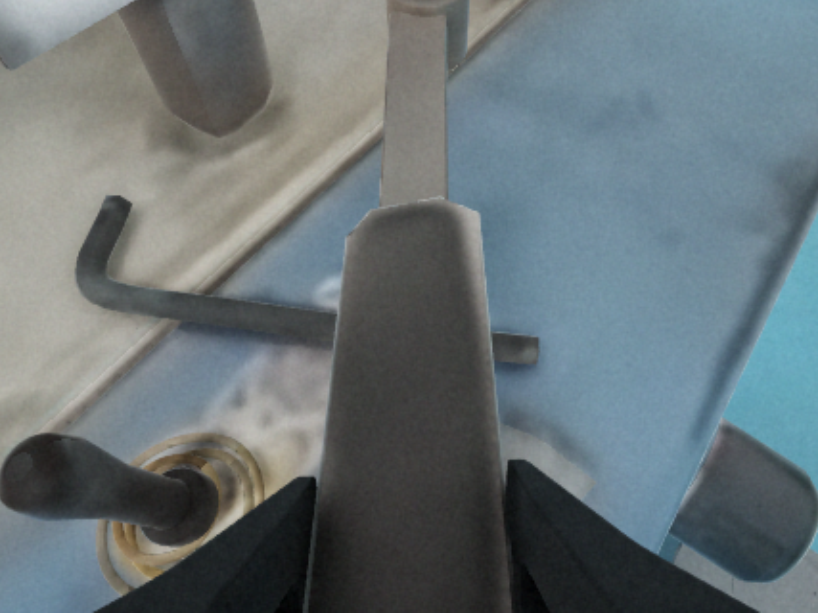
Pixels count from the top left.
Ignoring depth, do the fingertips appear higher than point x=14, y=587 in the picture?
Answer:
Yes.
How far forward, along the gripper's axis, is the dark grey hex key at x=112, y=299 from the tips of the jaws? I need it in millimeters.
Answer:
About 101 millimeters.
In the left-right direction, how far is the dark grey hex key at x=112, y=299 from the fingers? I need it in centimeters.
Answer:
Left 10.1 centimeters.
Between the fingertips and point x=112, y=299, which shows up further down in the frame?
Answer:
The fingertips.
